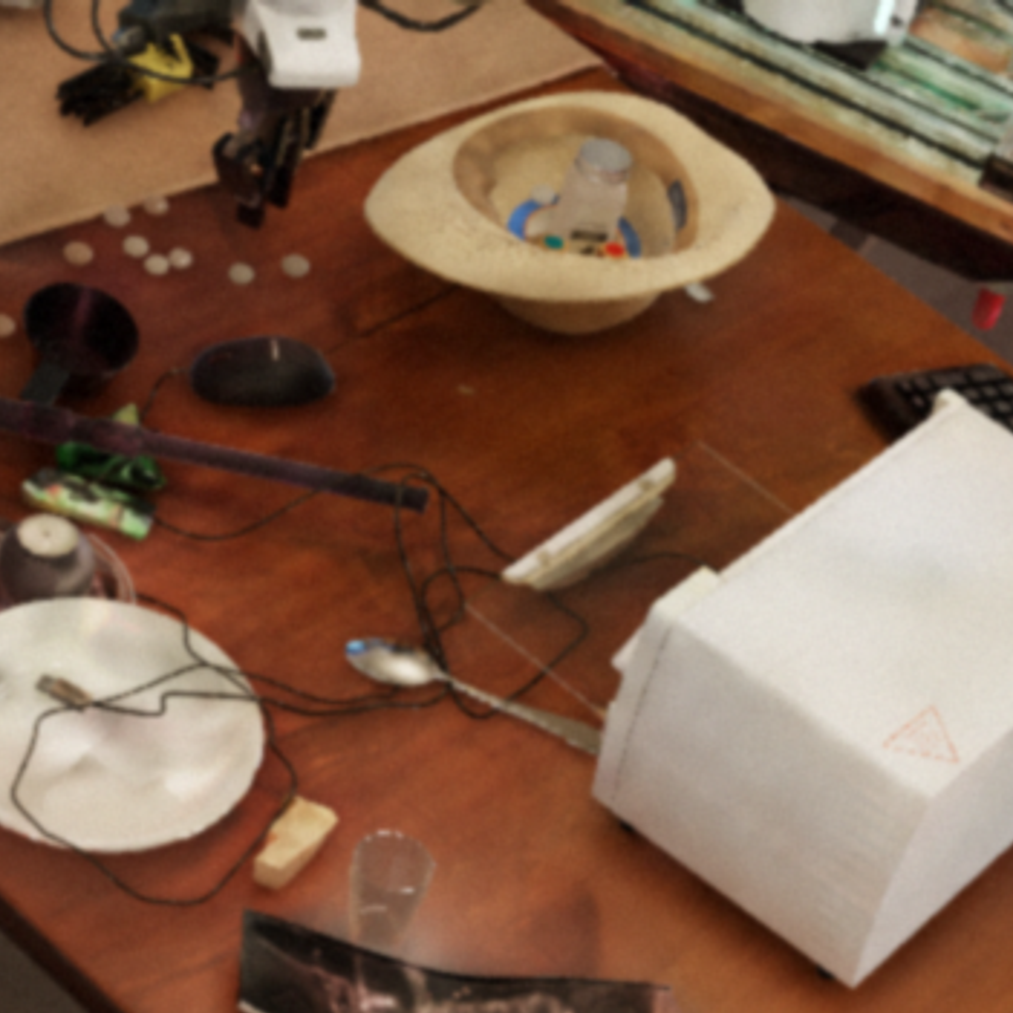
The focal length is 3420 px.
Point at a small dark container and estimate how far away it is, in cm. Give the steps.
Location: (76, 367)
Edges: (26, 341), (138, 348)
Apparent size = sqrt((138 - 26)^2 + (348 - 341)^2) = 112 px
Actual size: about 8.4 cm
Distance = focal length * actual size / apparent size = 3420 * 8.4 / 112 = 256.5 cm
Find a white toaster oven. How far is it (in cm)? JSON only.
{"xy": [731, 737], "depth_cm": 218.1}
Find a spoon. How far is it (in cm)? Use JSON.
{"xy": [405, 671], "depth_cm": 236.1}
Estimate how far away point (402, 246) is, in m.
2.588
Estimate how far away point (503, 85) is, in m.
2.908
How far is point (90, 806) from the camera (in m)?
2.222
